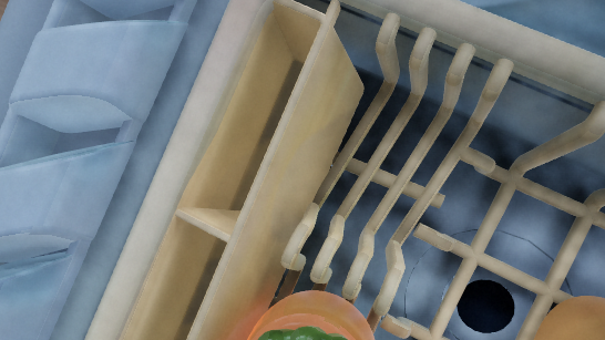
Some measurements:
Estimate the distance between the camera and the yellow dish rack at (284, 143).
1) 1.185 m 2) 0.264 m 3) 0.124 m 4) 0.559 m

3

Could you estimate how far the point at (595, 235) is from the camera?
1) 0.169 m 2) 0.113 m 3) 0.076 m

1

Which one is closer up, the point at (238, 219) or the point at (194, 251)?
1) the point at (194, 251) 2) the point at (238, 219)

2

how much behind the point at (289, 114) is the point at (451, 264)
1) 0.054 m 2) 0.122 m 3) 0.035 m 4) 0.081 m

1

